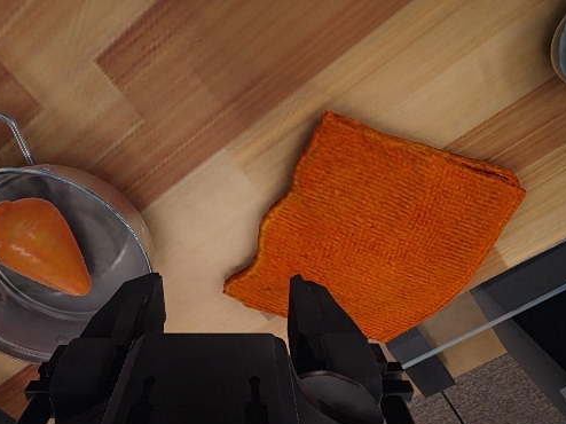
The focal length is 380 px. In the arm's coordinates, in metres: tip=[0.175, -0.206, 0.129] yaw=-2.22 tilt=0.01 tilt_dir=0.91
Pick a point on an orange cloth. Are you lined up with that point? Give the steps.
Orange cloth: at (392, 268)
Spot straight below the gripper: (230, 238)
Error right in the image ≈ 0.076 m
Error up in the image ≈ -0.009 m
Image right, in the arm's axes = (cos(yaw), sin(yaw)) = (cos(-2.22), sin(-2.22)) = (-0.605, -0.797)
Image up, in the arm's axes = (-sin(yaw), cos(yaw)) = (0.797, -0.605)
Move = error right * image right + error up * image up = 0.076 * (-0.605, -0.797) + (-0.009) * (0.797, -0.605) = (-0.053, -0.055) m
Target = tip + move = (0.175, -0.206) + (-0.053, -0.055) = (0.122, -0.261) m
Distance to move = sqrt((-0.053)^2 + (-0.055)^2) = 0.076 m
Lined up (within 0.02 m)? 0.076 >= 0.02, so no
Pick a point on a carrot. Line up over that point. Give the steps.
Carrot: at (42, 259)
Spot straight below the gripper: (230, 238)
Error right in the image ≈ -0.077 m
Error up in the image ≈ 0.004 m
Image right, in the arm's axes = (cos(yaw), sin(yaw)) = (cos(-2.22), sin(-2.22)) = (-0.605, -0.797)
Image up, in the arm's axes = (-sin(yaw), cos(yaw)) = (0.797, -0.605)
Move = error right * image right + error up * image up = -0.077 * (-0.605, -0.797) + 0.004 * (0.797, -0.605) = (0.050, 0.059) m
Target = tip + move = (0.175, -0.206) + (0.050, 0.059) = (0.225, -0.147) m
Distance to move = sqrt(0.050^2 + 0.059^2) = 0.077 m
Lined up already (within 0.02 m)? 0.077 >= 0.02, so no
